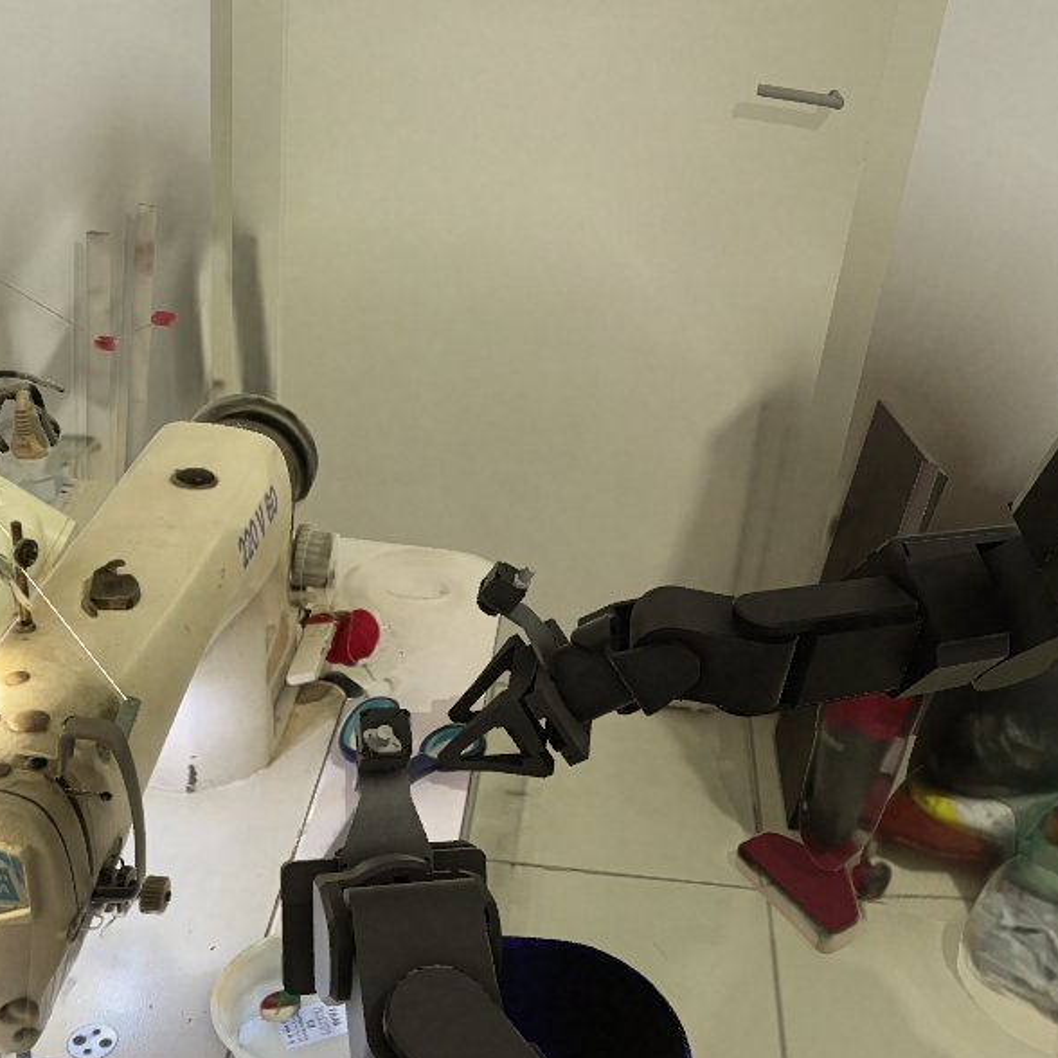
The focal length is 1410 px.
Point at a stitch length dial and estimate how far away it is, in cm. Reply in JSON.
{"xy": [303, 589], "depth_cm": 98.3}
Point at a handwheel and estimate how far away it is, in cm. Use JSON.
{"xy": [281, 425], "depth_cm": 101.0}
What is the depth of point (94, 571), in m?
0.757
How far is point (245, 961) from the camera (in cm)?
81.1
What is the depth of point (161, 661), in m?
0.746
